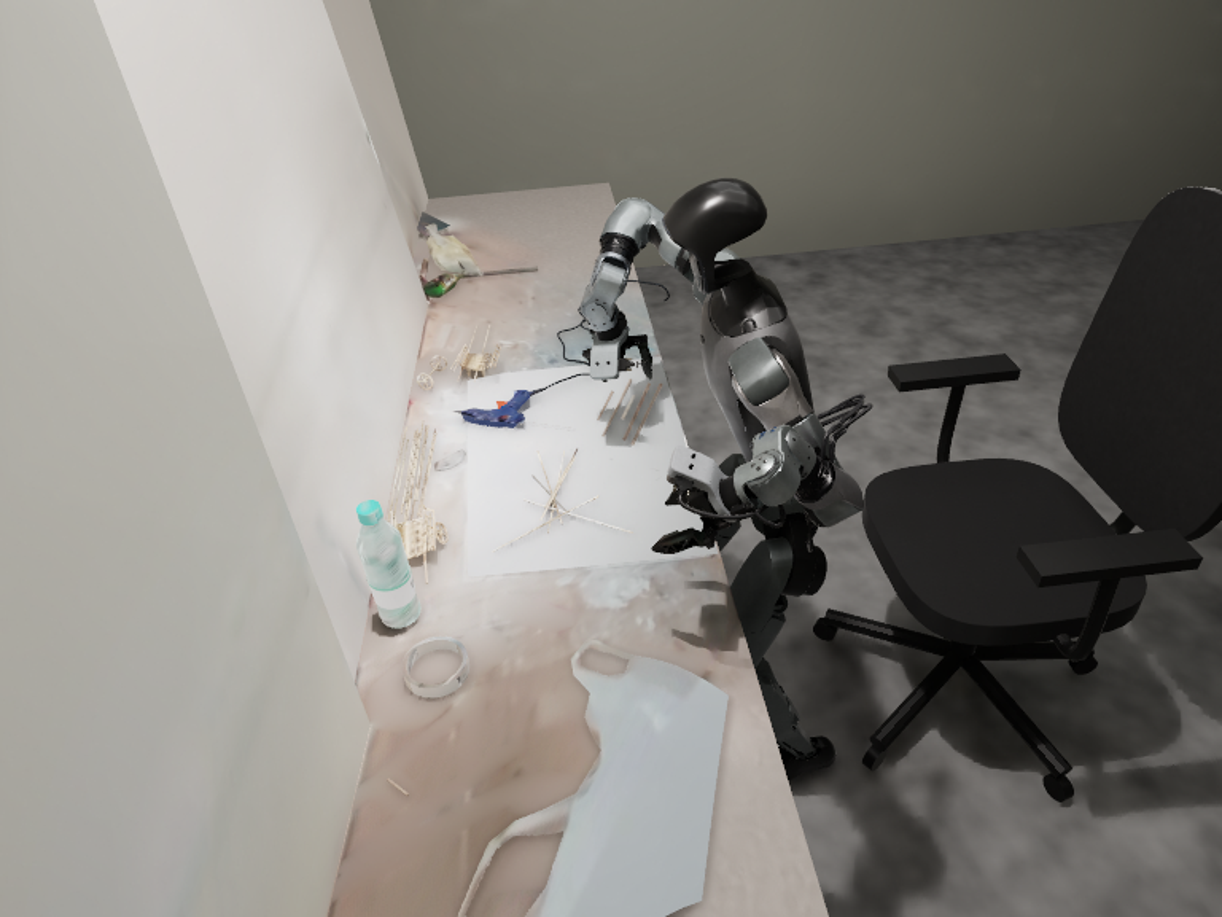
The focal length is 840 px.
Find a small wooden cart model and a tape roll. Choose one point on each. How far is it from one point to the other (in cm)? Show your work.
Small wooden cart model: at (409, 534), depth ≈ 133.5 cm
Tape roll: at (438, 691), depth ≈ 110.9 cm
Difference in the image plane ≈ 20.9 cm
Depth difference = 133.5 − 110.9 = 22.6 cm
Total distance = √(difference in the image plane² + depth difference²) = √(20.9² + 22.6²) = 30.8 cm
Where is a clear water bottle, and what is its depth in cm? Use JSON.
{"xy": [396, 573], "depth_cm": 115.7}
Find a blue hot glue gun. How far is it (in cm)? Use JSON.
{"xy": [502, 419], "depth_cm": 159.9}
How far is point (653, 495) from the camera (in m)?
1.424
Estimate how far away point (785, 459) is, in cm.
101.5
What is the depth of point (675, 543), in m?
1.067
